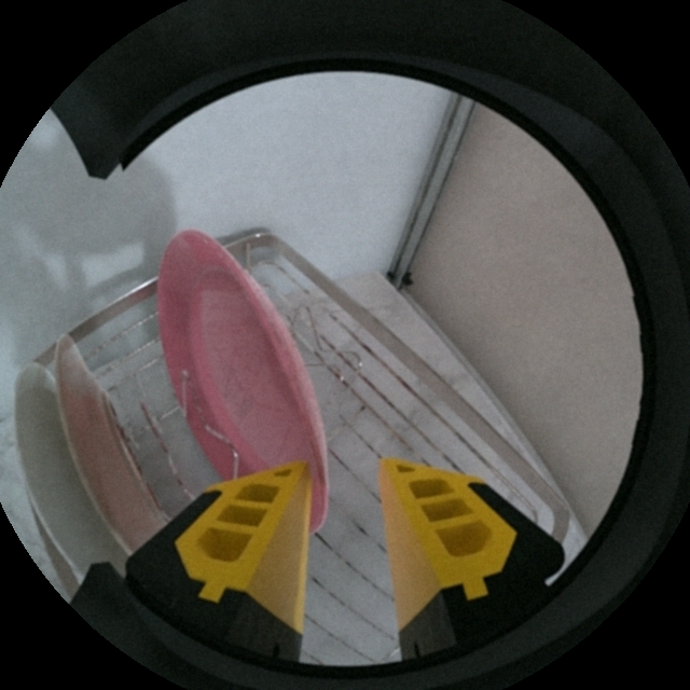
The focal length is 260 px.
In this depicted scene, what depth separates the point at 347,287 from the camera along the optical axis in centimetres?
39.0

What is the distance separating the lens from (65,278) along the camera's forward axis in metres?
0.140

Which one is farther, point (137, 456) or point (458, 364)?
point (458, 364)

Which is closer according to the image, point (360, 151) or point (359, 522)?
point (359, 522)

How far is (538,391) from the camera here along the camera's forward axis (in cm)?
30.3

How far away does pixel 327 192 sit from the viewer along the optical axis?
26.2 centimetres

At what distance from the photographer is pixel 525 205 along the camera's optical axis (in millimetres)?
231

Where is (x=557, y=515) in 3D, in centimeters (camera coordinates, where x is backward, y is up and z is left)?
(-13.0, -14.1, -17.5)

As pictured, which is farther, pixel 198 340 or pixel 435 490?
pixel 198 340

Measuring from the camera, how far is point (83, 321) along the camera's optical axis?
14.2cm

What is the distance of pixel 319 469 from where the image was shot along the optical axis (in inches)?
3.19

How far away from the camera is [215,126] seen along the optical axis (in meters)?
0.142

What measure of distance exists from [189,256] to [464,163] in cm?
35.1

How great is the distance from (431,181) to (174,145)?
32.2 centimetres

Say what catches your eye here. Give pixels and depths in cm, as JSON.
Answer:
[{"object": "metal wire dish rack", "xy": [542, 490], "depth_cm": 14.0}]

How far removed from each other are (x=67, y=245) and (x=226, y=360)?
200 mm

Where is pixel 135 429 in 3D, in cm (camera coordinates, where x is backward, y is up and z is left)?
(-20.8, -9.2, 22.7)

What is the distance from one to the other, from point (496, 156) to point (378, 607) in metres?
0.514
